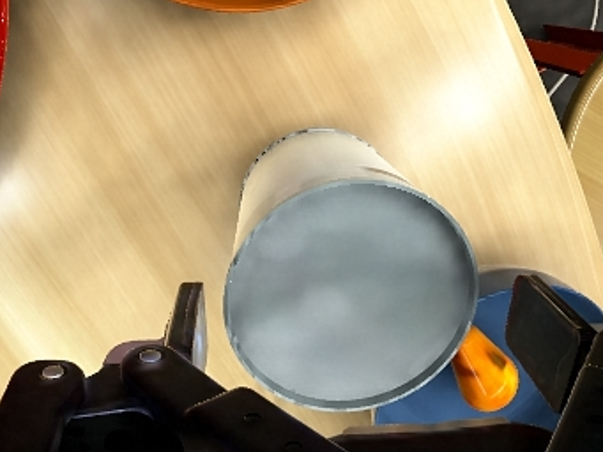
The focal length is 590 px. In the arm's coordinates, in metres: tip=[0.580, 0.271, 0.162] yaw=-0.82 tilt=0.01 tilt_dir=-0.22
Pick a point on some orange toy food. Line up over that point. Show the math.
Orange toy food: at (478, 359)
Spot straight below the gripper: (323, 202)
Offset right in the image ≈ 0.071 m
Offset up in the image ≈ -0.065 m
Image right, in the arm's axes = (cos(yaw), sin(yaw)) = (cos(-0.82), sin(-0.82)) = (0.682, -0.731)
Image up, in the arm's axes = (-sin(yaw), cos(yaw)) = (0.731, 0.682)
Move = offset right × image right + offset up × image up = 0.071 × (0.682, -0.731) + (-0.065) × (0.731, 0.682) = (0.001, -0.096) m
New position = tip + move = (0.580, 0.271) + (0.001, -0.096) = (0.581, 0.175) m
Distance to move = √(0.001² + (-0.096)²) = 0.096 m
Lined up already (within 0.02 m)? 0.096 ≥ 0.02, so no
